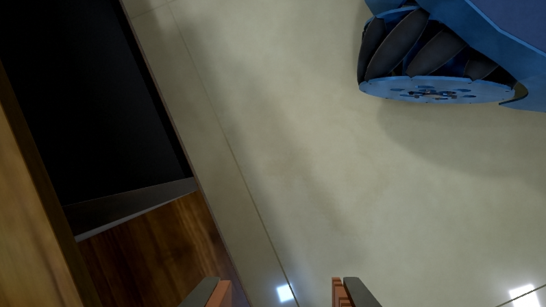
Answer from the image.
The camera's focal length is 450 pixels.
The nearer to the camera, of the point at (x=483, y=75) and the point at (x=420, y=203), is the point at (x=483, y=75).
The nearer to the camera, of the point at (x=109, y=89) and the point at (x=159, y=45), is the point at (x=109, y=89).
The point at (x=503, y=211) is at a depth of 64.9 centimeters.
